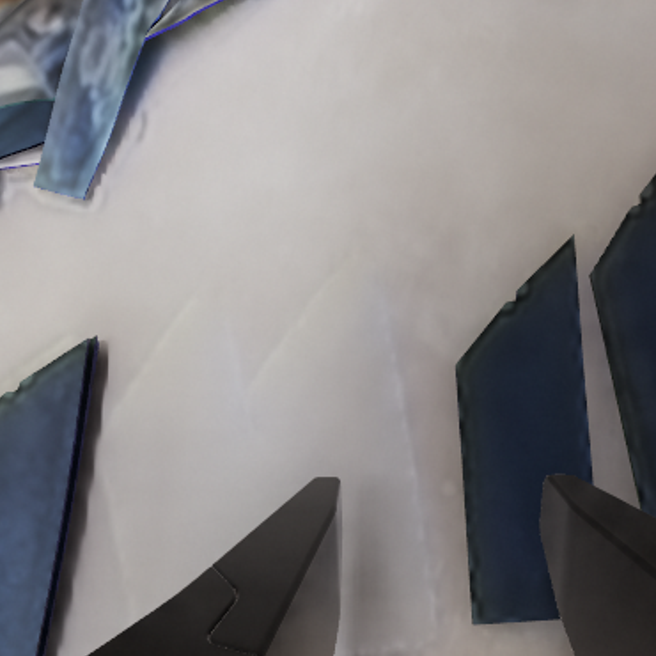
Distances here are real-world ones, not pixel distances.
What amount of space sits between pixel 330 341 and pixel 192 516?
41 millimetres

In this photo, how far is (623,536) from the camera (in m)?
0.080

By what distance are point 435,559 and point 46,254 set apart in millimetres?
93

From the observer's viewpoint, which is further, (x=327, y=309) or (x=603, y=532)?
(x=327, y=309)

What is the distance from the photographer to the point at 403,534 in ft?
0.407

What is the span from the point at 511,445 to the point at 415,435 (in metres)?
0.017

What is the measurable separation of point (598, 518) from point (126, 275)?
94 millimetres

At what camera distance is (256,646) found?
5.8 cm

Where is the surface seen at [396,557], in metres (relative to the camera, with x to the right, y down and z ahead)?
(0.012, 0.042, 0.123)

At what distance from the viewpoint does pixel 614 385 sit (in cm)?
12.5

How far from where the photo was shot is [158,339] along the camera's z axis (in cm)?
13.3

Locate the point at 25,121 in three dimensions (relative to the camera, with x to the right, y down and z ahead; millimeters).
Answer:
(-57, -38, 139)

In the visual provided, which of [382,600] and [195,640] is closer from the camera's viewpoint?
[195,640]

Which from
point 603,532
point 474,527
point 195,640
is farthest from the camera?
point 474,527

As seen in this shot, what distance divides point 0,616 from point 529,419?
0.100 meters

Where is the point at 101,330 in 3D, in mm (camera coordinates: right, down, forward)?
(-43, 1, 134)

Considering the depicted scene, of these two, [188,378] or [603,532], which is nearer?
[603,532]

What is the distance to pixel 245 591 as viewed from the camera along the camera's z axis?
6.9 cm

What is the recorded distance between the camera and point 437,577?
0.402 feet

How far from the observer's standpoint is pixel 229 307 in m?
0.133

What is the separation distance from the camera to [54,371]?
4.99 inches

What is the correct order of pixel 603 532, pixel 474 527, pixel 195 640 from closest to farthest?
pixel 195 640
pixel 603 532
pixel 474 527
